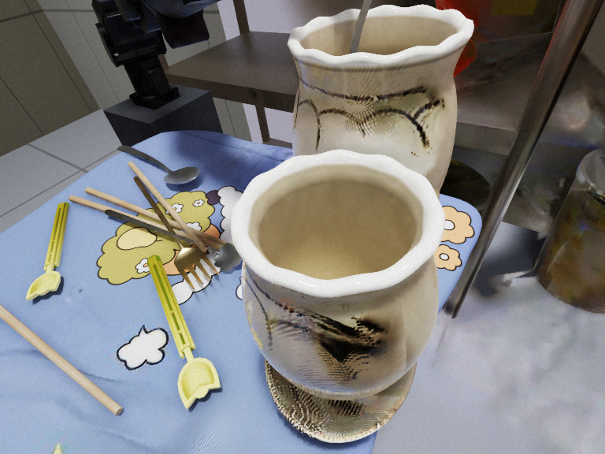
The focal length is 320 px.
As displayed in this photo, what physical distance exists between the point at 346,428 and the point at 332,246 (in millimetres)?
94

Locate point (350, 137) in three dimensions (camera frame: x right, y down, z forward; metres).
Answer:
(0.022, -0.041, 0.144)

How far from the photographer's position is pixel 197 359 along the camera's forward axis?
0.665 feet

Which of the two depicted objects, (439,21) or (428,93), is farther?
(439,21)

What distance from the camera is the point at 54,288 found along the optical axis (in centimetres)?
25.5

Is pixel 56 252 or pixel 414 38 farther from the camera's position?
pixel 56 252

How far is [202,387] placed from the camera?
187 mm

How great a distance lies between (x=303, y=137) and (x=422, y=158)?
5.9 cm

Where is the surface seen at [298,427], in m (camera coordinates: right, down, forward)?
(-0.002, 0.099, 0.156)

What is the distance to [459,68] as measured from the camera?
0.514m

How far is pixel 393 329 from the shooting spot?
0.351 ft

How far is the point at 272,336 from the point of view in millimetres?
117

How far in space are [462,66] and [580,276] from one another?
1.722 ft

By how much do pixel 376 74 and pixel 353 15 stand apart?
0.264 ft

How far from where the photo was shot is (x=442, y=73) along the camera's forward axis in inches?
5.28

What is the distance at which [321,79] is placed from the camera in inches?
5.41

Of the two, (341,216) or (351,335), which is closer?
(351,335)

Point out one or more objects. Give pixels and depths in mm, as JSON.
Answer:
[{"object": "ceramic double utensil holder", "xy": [332, 204], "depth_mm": 161}, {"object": "gold fork", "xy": [191, 253], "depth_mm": 278}, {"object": "single wooden stick", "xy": [32, 340], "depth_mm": 226}, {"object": "silver spoon", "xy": [171, 178], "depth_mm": 366}]
